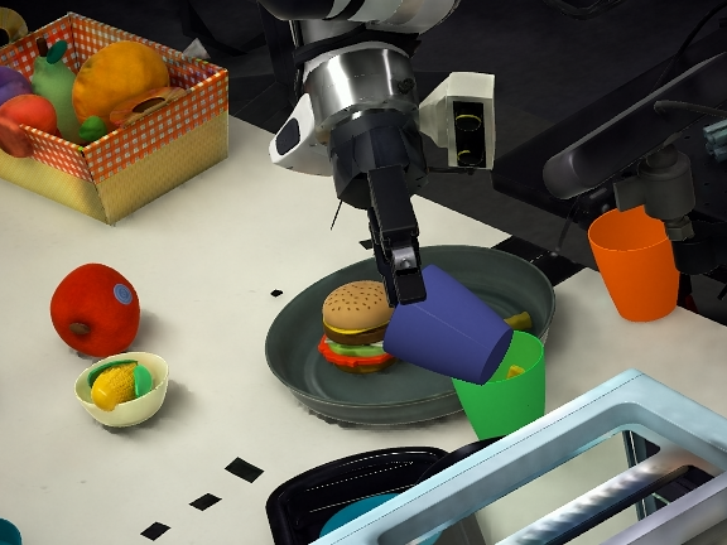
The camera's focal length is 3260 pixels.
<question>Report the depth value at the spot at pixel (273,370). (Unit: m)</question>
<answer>2.73</answer>
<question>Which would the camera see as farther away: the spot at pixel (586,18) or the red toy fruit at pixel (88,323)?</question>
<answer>red toy fruit at pixel (88,323)</answer>
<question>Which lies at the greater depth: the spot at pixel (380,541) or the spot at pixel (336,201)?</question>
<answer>spot at pixel (336,201)</answer>
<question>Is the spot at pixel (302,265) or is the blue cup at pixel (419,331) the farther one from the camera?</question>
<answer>spot at pixel (302,265)</answer>
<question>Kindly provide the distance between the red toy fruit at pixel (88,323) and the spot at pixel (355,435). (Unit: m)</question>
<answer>0.30</answer>
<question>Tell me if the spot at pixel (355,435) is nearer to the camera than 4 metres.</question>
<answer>Yes</answer>
